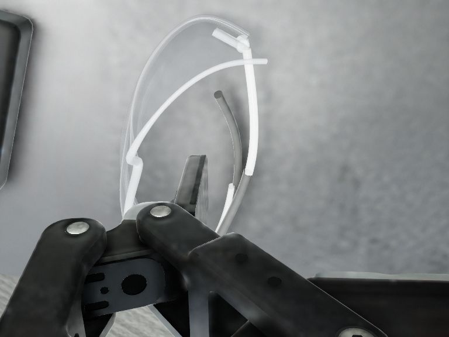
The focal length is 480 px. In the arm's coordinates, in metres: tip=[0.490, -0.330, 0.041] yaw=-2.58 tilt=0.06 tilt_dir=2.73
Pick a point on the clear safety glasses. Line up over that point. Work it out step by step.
Clear safety glasses: at (200, 44)
Spot straight below the gripper: (299, 80)
Error right in the picture ≈ -0.048 m
Error up in the picture ≈ 0.027 m
Picture right, in the arm's axes = (cos(yaw), sin(yaw)) = (cos(-2.58), sin(-2.58)) = (-0.846, -0.533)
Picture up, in the arm's axes = (-sin(yaw), cos(yaw)) = (0.533, -0.846)
Move = error right × picture right + error up × picture up = -0.048 × (-0.846, -0.533) + 0.027 × (0.533, -0.846) = (0.055, 0.003) m
Target = tip + move = (0.490, -0.330) + (0.055, 0.003) = (0.545, -0.327) m
Length of the move = √(0.055² + 0.003²) = 0.055 m
Already lined up (within 0.02 m)? 0.055 ≥ 0.02, so no
